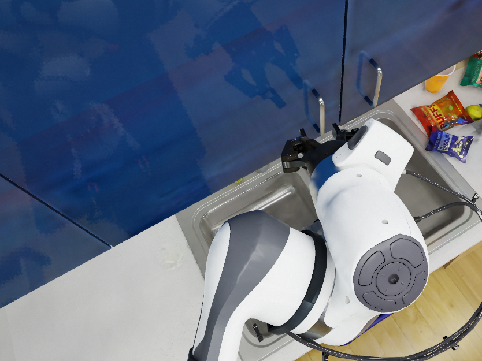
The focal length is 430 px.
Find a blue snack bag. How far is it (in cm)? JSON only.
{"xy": [452, 148], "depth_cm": 134.2}
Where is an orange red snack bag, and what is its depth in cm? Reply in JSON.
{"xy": [432, 115], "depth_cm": 141.5}
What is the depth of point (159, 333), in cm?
118.8
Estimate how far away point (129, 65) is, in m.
0.450
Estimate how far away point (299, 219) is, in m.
1.447
